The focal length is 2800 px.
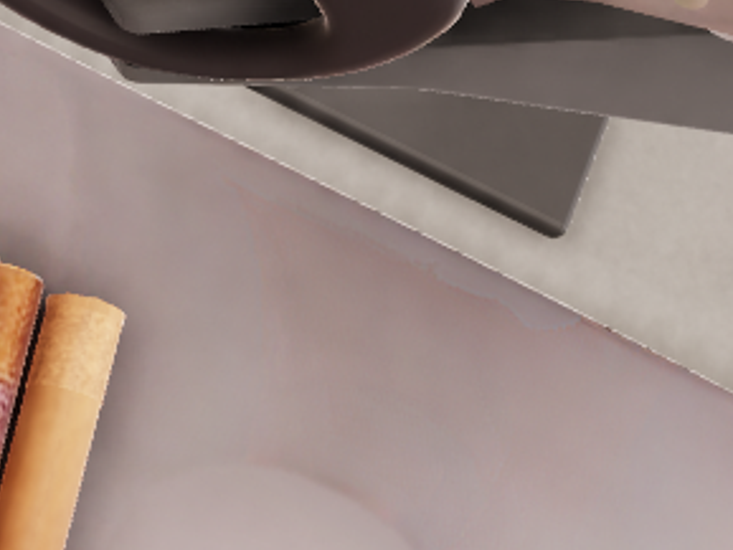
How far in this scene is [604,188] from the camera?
3.433 feet

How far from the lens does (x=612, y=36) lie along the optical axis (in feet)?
1.002

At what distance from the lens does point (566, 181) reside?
103.4cm

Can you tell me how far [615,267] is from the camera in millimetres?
1041

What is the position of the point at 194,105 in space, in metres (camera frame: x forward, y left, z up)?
(1.006, 0.062, 0.061)

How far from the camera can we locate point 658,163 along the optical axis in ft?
3.464

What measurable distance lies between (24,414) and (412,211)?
1.310 feet

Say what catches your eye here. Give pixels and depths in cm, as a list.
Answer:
- brown stick [31,536]: 62.8 cm

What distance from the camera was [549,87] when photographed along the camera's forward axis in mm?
310

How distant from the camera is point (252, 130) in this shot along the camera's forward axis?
3.315 feet

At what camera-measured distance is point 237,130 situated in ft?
3.312

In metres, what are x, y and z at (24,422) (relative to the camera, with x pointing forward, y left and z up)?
(0.639, 0.078, -0.034)

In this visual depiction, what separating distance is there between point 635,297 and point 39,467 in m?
0.447

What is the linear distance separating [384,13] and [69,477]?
0.371m

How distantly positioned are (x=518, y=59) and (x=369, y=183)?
715 millimetres

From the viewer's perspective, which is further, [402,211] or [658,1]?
[402,211]

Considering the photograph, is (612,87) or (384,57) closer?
(384,57)

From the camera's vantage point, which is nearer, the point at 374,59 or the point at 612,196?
the point at 374,59
